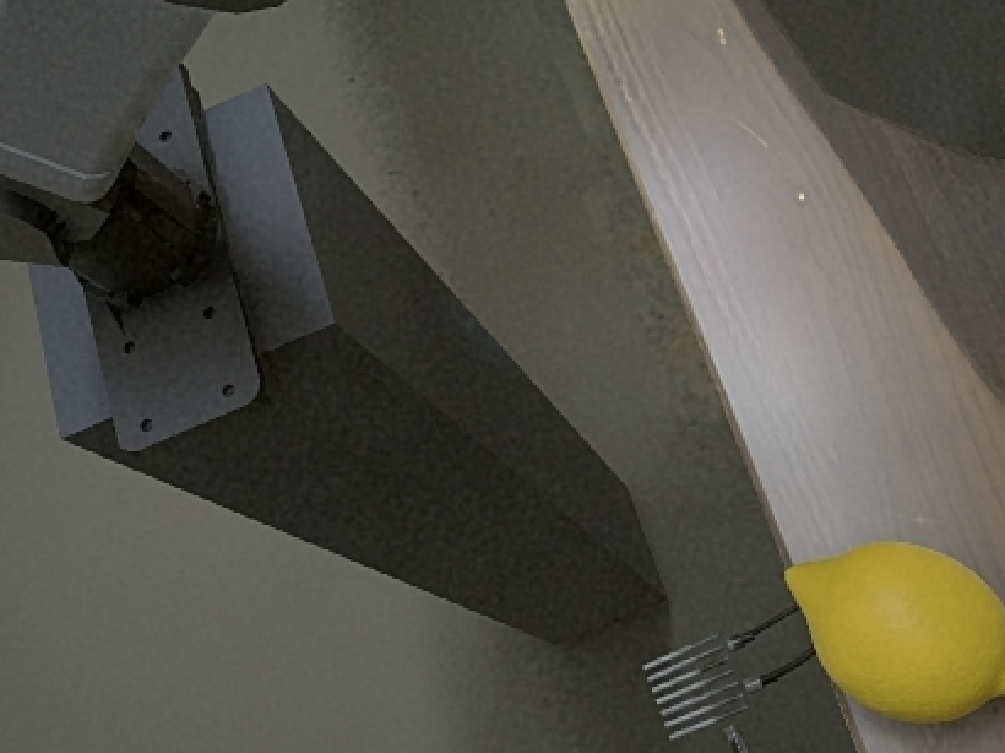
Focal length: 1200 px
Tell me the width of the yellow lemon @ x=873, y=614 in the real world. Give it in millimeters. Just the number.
64

